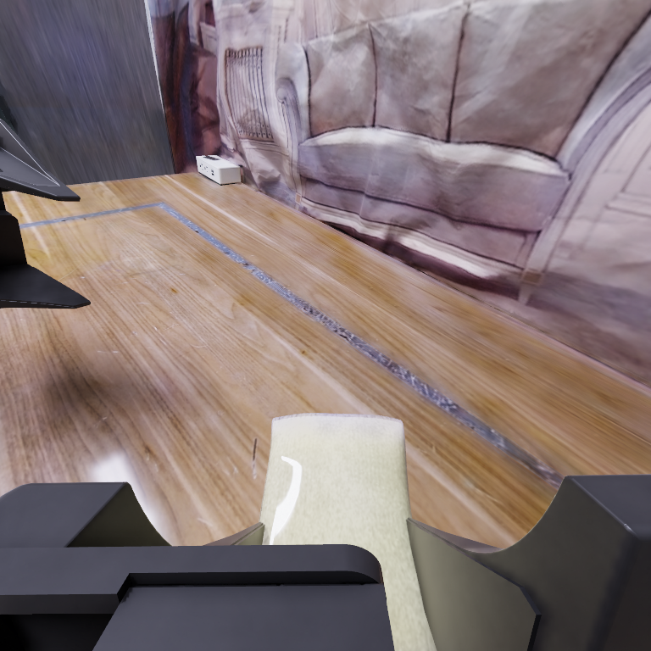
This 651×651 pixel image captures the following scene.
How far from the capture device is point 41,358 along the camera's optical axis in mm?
329

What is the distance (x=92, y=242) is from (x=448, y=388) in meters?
0.66

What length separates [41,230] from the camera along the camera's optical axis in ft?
1.77

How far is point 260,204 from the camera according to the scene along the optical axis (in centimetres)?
76.2

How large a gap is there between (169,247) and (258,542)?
56.6cm

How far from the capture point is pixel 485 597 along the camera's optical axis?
2.68 inches

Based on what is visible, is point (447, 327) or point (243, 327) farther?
point (447, 327)

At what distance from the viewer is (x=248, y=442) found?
283mm

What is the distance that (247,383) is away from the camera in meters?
0.34

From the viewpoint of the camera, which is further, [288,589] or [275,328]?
[275,328]

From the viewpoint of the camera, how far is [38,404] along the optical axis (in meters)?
0.29

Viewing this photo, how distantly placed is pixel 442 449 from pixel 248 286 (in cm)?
37.0

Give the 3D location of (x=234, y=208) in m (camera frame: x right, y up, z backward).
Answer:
(-0.233, 0.298, -0.721)

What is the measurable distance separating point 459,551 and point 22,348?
1.562 feet

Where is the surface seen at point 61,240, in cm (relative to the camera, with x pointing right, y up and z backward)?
(-48.9, 15.8, -52.3)

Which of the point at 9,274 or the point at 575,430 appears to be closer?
the point at 9,274

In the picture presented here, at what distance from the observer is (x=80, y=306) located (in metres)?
0.21
